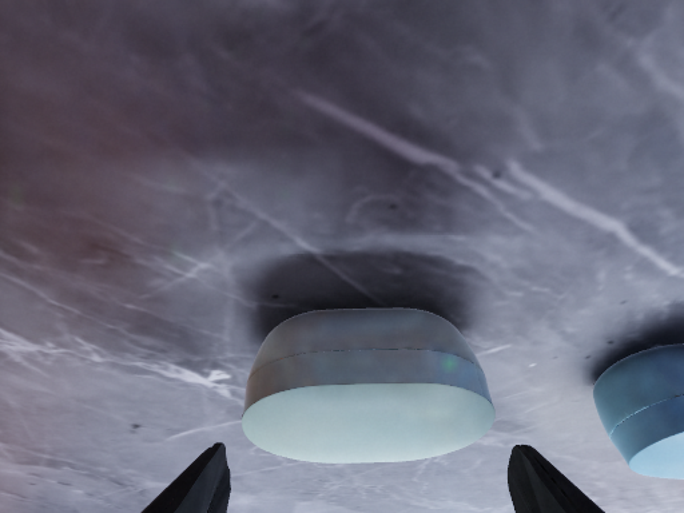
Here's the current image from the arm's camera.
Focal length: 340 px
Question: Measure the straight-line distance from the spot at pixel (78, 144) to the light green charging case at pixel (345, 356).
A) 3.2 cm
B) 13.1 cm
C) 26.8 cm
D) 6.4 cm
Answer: D

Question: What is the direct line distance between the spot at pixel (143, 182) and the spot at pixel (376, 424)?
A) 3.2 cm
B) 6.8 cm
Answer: B

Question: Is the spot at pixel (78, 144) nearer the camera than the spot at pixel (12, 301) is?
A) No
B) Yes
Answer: B

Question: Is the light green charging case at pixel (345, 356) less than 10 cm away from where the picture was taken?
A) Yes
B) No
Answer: A

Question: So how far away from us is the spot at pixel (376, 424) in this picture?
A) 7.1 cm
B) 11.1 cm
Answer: A

